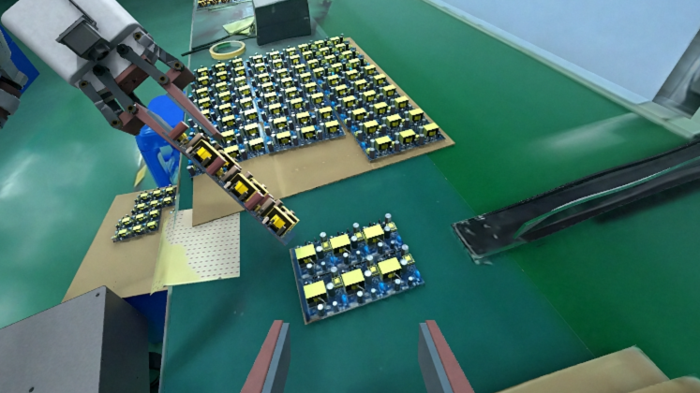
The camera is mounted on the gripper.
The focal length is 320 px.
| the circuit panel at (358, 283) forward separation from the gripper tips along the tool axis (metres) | 0.18 |
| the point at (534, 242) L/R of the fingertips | right |
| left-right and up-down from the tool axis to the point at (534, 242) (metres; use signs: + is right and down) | (0.22, 0.04) |
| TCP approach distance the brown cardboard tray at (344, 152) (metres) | 0.38 |
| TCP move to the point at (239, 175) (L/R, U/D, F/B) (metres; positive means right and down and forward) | (-0.09, -0.05, 0.13) |
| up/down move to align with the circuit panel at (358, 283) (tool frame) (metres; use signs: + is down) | 0.07 |
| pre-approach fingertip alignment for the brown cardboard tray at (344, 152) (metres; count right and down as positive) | (-0.01, -0.05) |
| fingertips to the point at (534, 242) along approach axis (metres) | 0.22 |
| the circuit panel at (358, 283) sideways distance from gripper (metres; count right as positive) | 0.01 |
